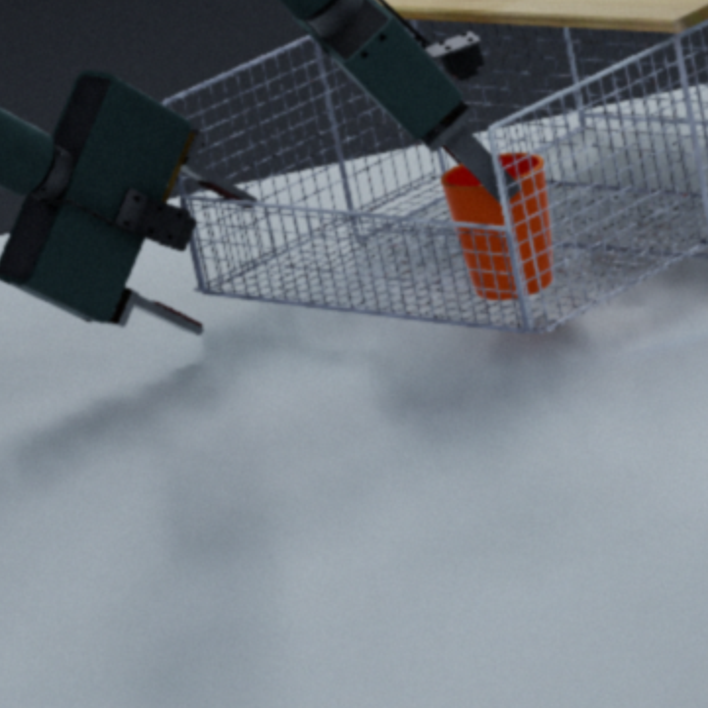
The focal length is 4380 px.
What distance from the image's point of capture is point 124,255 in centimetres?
296.2

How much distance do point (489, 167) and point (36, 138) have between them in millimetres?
303

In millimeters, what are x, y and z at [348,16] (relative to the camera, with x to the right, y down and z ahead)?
(-4, -220, 2851)

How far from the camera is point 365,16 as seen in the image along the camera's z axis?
2837mm

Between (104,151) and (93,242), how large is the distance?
6.1 centimetres

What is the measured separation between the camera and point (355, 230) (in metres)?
3.207

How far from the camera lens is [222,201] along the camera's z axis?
9.951ft

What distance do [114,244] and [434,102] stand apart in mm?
267

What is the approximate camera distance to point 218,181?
9.892 feet

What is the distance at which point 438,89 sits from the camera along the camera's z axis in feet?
9.247

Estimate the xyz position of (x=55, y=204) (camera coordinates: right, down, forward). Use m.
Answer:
(-0.199, -0.100, 2.931)

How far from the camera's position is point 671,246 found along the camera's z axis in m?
2.967

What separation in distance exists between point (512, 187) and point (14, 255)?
1.121ft

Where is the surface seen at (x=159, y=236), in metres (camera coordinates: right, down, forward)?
(-0.131, -0.079, 2.950)

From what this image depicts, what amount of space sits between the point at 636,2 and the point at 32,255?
0.442 metres

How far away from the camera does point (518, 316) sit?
289.3 centimetres

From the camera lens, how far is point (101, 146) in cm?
293.7

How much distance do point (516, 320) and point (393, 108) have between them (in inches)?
6.81
